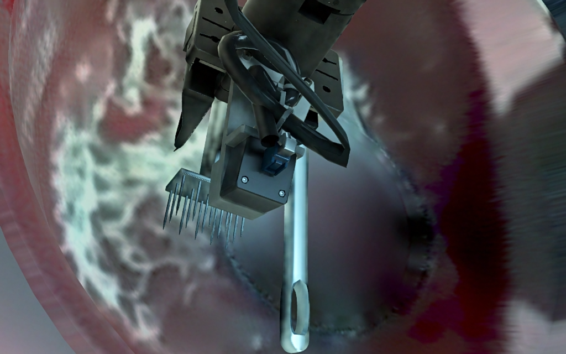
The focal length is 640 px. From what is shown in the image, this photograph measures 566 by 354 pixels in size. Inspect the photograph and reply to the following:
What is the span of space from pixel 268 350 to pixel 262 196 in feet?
0.51

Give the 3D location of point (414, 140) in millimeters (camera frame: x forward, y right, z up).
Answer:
(561, 115, 32)

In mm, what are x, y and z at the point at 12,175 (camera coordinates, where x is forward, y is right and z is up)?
(252, -106, 1)

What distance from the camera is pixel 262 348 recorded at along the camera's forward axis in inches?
17.03

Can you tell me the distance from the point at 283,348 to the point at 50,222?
0.579ft

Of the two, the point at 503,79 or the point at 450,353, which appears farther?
the point at 503,79

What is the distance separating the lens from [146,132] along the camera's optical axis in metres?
0.45

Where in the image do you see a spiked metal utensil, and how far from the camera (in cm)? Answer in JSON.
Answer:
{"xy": [187, 181], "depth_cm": 42.9}

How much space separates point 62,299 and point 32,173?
0.13 meters

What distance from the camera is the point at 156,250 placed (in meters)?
0.42

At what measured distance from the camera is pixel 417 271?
51.9 cm

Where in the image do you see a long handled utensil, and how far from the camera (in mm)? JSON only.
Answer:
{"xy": [292, 261], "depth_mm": 450}

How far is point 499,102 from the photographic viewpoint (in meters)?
0.53

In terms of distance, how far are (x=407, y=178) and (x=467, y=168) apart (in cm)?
5.1

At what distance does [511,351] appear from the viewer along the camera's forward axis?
440 mm

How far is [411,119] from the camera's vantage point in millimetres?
563

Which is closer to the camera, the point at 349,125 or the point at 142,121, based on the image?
the point at 142,121

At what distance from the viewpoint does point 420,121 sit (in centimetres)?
56.2

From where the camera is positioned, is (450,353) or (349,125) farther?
(349,125)
